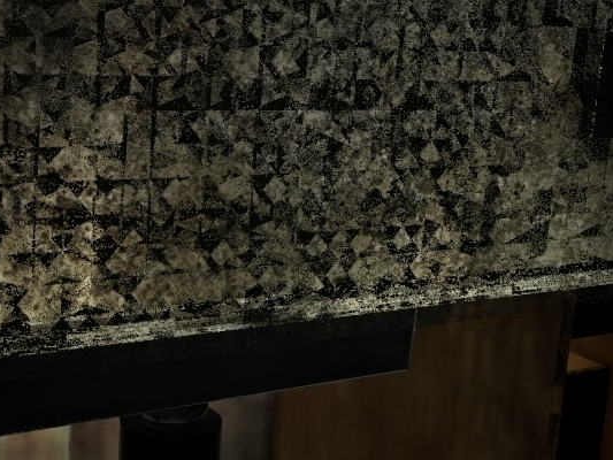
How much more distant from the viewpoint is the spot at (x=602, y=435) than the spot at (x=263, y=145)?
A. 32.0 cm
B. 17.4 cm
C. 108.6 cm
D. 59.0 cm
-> D
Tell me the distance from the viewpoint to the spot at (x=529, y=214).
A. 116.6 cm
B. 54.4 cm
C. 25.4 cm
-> A
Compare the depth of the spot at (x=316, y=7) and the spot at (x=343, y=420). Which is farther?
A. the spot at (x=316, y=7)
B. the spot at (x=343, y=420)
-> B
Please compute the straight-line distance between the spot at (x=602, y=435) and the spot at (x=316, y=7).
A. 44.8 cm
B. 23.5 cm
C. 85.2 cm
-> C
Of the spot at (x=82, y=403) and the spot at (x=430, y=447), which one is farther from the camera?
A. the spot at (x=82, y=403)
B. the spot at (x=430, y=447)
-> B
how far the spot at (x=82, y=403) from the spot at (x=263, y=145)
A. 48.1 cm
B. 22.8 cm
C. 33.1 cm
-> C
